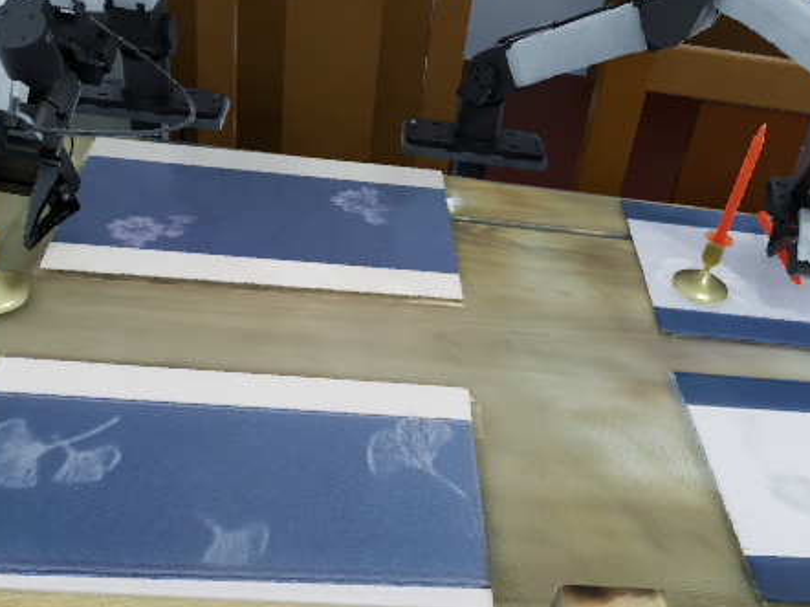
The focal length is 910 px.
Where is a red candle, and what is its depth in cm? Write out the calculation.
Position in the image: (735, 198)
Edges: (717, 243), (765, 123)
Size in pixels = √((765 − 717)² + (243 − 123)²) = 129 px
Actual size ≈ 14.5 cm
Distance = focal length × actual size ÷ size in pixels = 910 × 14.5 ÷ 129 = 102.3 cm
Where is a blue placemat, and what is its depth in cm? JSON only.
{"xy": [206, 231], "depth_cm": 104.7}
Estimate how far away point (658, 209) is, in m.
1.25
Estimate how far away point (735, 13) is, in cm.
99.9
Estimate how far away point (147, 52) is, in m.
1.19
